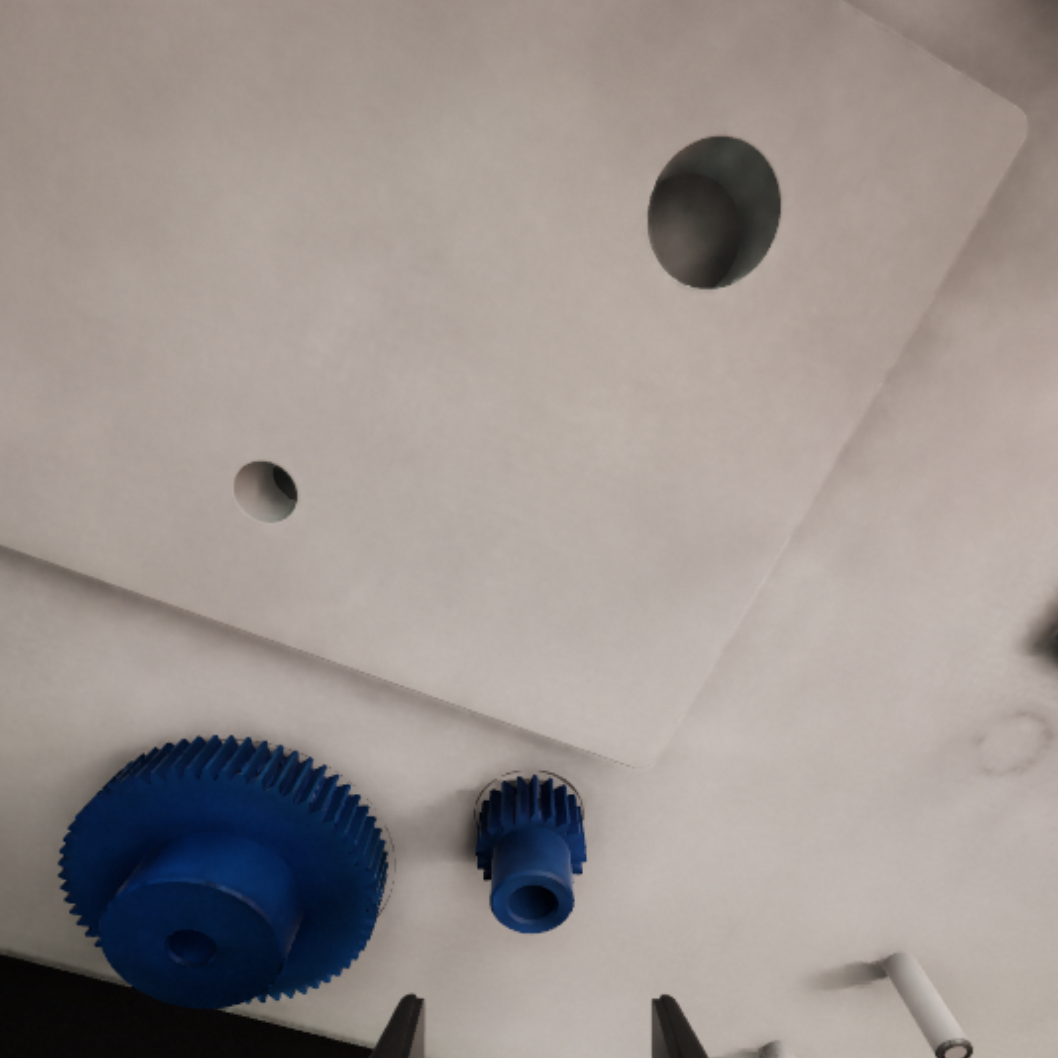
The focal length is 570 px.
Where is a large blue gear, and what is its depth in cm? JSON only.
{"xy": [304, 862], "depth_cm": 11.1}
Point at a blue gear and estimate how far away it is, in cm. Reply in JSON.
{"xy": [522, 819], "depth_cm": 10.7}
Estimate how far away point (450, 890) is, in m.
0.127
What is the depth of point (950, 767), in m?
0.118
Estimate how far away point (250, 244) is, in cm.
7.2
